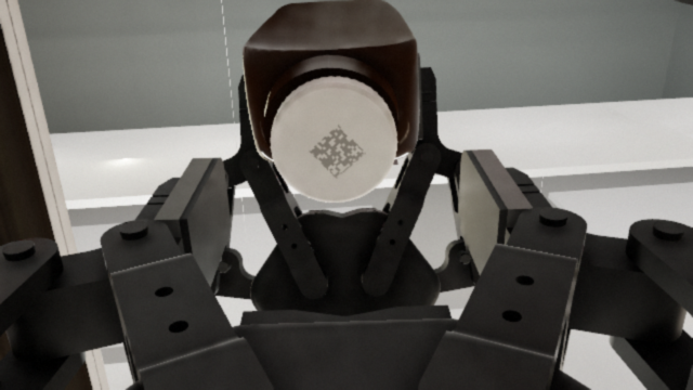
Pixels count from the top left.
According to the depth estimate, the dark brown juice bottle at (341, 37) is 20.7 cm from the camera.
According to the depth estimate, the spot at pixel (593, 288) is 10.7 cm from the camera.
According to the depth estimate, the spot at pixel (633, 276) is 10.4 cm from the camera.
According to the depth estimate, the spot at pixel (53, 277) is 10.4 cm from the camera.
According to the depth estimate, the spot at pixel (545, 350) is 7.0 cm from the camera.
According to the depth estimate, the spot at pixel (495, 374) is 6.3 cm from the camera.
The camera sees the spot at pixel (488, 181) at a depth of 13.0 cm.
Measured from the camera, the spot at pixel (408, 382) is 7.5 cm away.
